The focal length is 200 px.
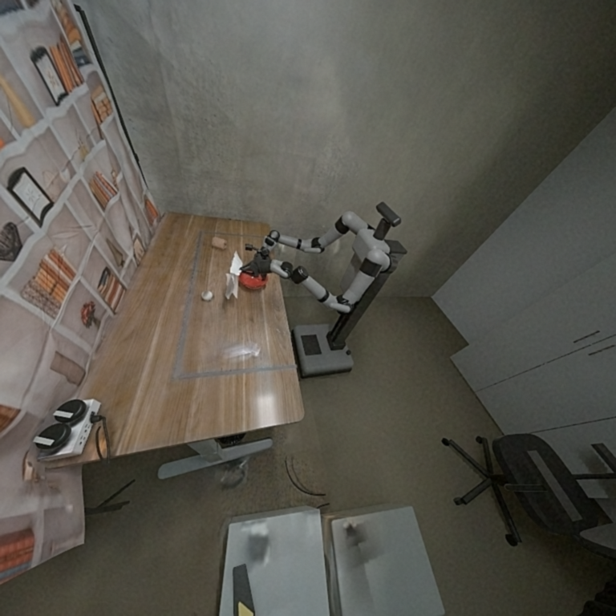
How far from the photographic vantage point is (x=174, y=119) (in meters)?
1.11

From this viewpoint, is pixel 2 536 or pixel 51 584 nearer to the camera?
pixel 2 536

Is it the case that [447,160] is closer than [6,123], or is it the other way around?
[6,123]

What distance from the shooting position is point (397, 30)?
1041 millimetres

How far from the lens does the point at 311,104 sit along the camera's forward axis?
46.60 inches

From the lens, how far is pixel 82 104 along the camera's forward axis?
73.4 centimetres

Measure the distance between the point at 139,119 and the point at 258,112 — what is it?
0.64 meters

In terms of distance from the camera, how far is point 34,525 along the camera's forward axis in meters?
0.45

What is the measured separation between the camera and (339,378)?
1.85 metres

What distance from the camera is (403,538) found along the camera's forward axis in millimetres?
1048

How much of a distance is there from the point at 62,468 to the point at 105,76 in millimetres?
1535

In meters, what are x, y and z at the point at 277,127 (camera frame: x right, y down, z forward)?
(-0.185, -1.108, 1.228)

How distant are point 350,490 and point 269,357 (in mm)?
1189

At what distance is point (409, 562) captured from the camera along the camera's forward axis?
0.99 m

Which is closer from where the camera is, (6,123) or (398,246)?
(6,123)

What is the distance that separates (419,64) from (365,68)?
0.33 m

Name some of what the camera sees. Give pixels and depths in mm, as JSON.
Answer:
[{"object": "white power strip", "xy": [79, 427], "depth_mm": 563}, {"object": "black charger", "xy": [67, 411], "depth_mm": 563}, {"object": "light grey box", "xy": [271, 541], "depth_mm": 927}]

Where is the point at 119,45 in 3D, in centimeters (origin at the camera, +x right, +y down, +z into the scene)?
(-85.0, -118.7, 90.2)
